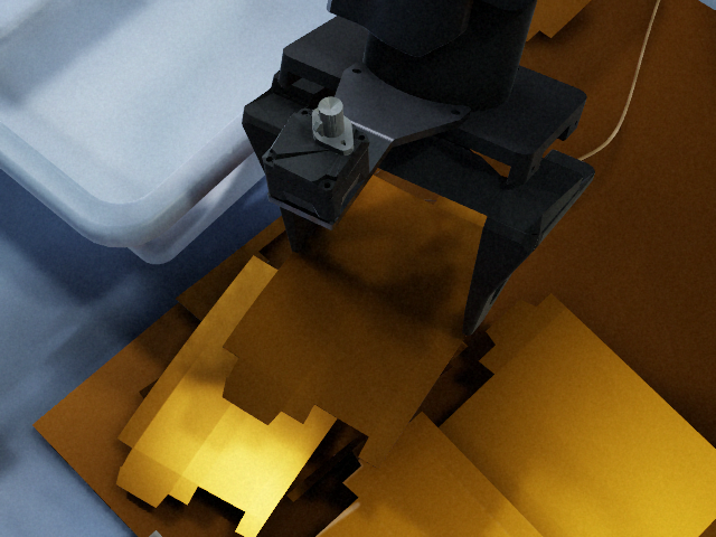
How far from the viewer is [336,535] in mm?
508

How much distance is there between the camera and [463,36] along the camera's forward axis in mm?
423

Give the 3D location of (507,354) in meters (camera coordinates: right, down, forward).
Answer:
(0.066, 0.038, 0.544)

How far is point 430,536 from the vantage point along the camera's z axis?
0.511m

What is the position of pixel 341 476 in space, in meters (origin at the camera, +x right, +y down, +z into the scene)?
(-0.007, 0.091, 0.545)

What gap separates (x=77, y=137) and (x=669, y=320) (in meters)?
0.319

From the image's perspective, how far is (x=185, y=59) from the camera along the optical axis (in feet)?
2.240

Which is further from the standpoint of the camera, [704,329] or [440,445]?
[704,329]

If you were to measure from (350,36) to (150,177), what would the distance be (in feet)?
0.661

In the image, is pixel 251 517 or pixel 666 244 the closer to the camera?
pixel 251 517

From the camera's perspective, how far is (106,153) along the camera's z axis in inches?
25.65

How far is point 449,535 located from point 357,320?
96mm

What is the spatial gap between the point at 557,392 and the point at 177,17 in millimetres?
316

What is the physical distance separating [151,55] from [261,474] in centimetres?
26.9

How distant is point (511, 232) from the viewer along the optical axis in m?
0.438

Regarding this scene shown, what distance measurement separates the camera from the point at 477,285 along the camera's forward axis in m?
0.473

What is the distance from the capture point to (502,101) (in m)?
0.452

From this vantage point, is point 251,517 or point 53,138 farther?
point 53,138

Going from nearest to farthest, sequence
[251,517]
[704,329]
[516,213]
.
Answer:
[516,213]
[251,517]
[704,329]

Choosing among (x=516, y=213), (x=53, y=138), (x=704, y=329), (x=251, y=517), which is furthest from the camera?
(x=53, y=138)

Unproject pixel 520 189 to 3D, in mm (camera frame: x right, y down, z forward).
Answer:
(57, -28, 435)

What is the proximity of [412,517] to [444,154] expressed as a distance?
0.529 feet

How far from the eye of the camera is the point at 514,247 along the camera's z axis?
442mm
